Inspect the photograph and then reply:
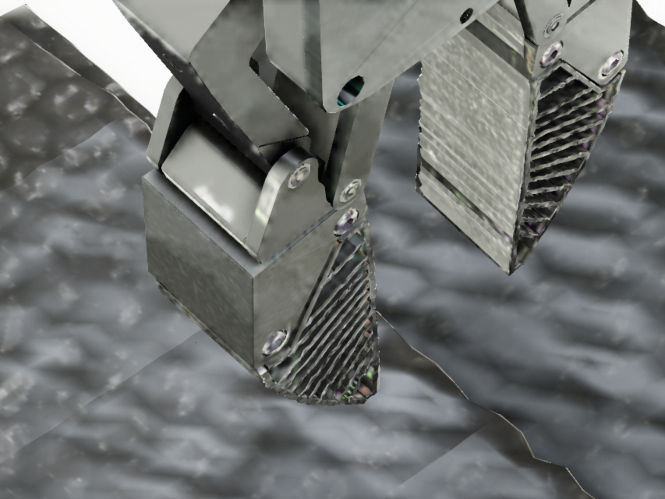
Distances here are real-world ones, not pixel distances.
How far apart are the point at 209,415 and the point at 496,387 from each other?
0.057 meters

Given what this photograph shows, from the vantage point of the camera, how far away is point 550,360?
47.8cm

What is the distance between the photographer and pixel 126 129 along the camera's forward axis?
50.2 centimetres

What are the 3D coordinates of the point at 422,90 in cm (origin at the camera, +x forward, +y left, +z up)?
(43.4, -1.6, 2.9)

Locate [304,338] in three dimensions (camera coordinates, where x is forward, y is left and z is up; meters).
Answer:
(0.400, 0.005, -0.015)

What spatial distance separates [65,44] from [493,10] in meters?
0.152

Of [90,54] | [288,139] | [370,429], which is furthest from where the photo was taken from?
[90,54]

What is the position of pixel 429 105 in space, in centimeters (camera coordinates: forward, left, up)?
(43.6, -1.8, 2.6)

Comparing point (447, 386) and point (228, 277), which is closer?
point (228, 277)

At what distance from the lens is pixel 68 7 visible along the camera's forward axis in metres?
0.531

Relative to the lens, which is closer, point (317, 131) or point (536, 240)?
point (317, 131)

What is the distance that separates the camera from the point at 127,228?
0.488 m

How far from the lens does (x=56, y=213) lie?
49.0 cm

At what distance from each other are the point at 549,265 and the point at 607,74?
2.97 inches

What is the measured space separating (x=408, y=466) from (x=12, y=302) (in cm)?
8.7

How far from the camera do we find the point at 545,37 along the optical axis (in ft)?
1.289

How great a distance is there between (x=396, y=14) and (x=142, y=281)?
0.174 metres

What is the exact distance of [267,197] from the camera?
0.362m

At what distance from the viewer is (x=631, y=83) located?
0.512m

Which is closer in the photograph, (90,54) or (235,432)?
(235,432)

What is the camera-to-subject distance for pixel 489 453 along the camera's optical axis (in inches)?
18.06

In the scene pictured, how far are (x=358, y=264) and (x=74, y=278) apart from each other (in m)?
0.102

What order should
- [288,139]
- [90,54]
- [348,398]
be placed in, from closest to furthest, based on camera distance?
[288,139] → [348,398] → [90,54]
